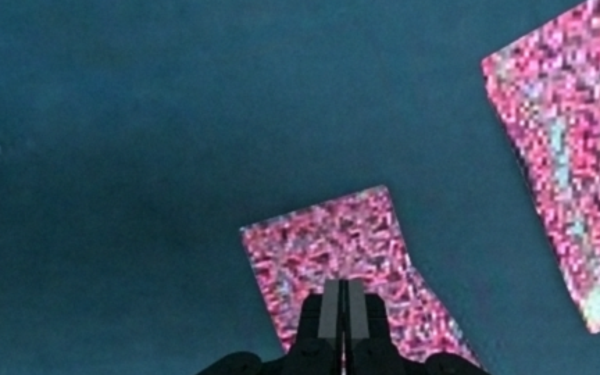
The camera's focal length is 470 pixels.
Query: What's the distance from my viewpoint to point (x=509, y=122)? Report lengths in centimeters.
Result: 23.6 centimeters
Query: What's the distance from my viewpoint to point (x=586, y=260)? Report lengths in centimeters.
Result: 25.4 centimeters
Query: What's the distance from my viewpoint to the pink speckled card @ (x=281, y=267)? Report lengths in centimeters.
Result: 27.2 centimeters
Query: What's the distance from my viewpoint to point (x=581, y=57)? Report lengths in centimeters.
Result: 22.3 centimeters
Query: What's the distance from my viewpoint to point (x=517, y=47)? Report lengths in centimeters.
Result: 22.6 centimeters
